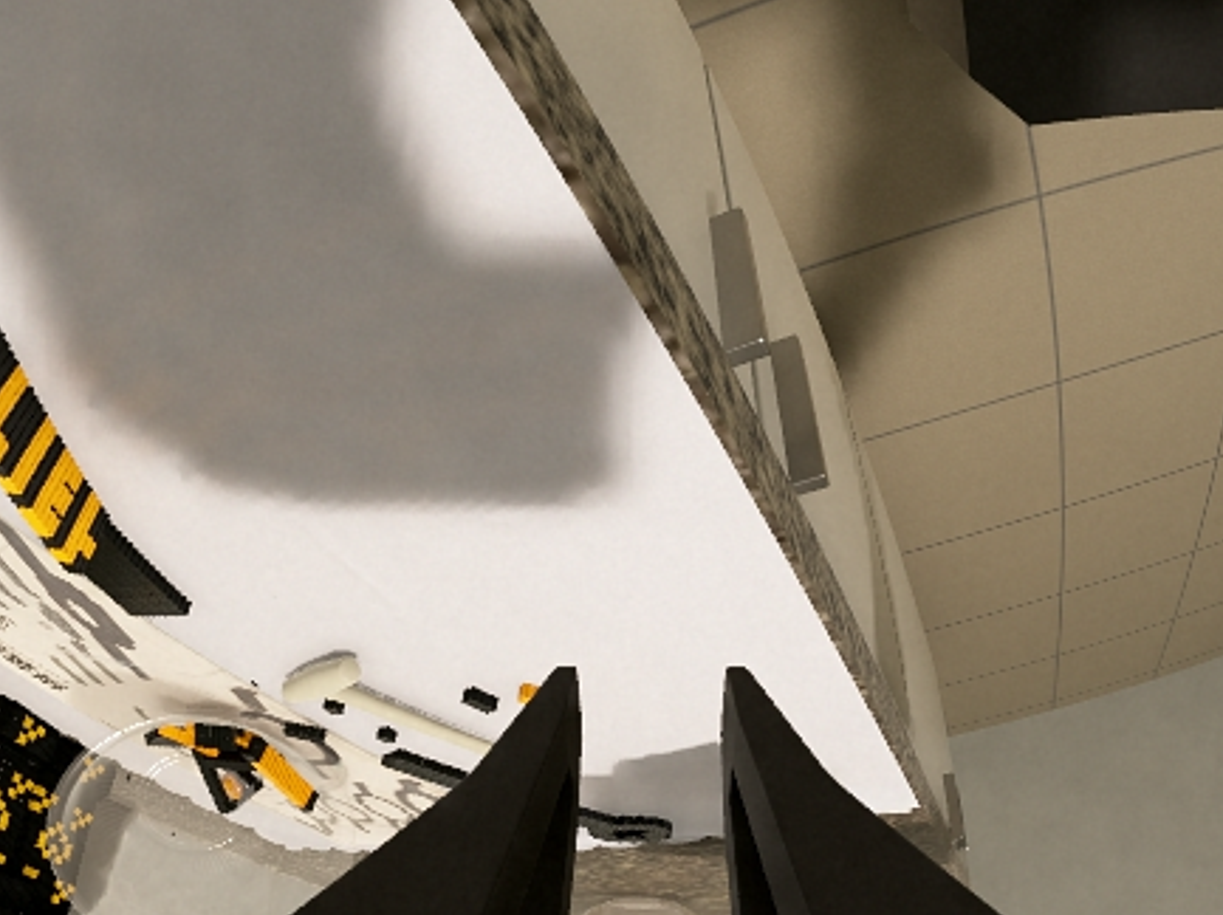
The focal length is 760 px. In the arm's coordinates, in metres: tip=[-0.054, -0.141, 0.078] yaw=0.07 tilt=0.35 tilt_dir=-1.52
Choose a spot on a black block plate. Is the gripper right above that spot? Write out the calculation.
Black block plate: at (134, 597)
Where the gripper would land: (654, 384)
Gap right in the image ~ -0.183 m
Gap up in the image ~ -0.091 m
Image right, in the arm's axes = (cos(yaw), sin(yaw)) = (cos(0.07), sin(0.07)) = (0.998, 0.070)
Image up, in the arm's axes = (-sin(yaw), cos(yaw)) = (-0.070, 0.998)
Move = gap right * image right + gap up * image up = -0.183 * (0.998, 0.070) + (-0.091) * (-0.070, 0.998) = (-0.176, -0.104) m
New position = tip + move = (-0.054, -0.141) + (-0.176, -0.104) = (-0.230, -0.245) m
Length of the move = sqrt((-0.176)**2 + (-0.104)**2) = 0.204 m
Lined up (within 0.02 m)? 0.204 >= 0.02, so no
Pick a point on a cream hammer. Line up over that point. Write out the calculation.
Cream hammer: at (300, 684)
Where the gripper would land: (654, 384)
Gap right in the image ~ -0.132 m
Gap up in the image ~ -0.141 m
Image right, in the arm's axes = (cos(yaw), sin(yaw)) = (cos(0.07), sin(0.07)) = (0.998, 0.070)
Image up, in the arm's axes = (-sin(yaw), cos(yaw)) = (-0.070, 0.998)
Move = gap right * image right + gap up * image up = -0.132 * (0.998, 0.070) + (-0.141) * (-0.070, 0.998) = (-0.122, -0.150) m
New position = tip + move = (-0.054, -0.141) + (-0.122, -0.150) = (-0.176, -0.291) m
Length of the move = sqrt((-0.122)**2 + (-0.150)**2) = 0.193 m
Lined up already (within 0.02 m)? 0.193 >= 0.02, so no
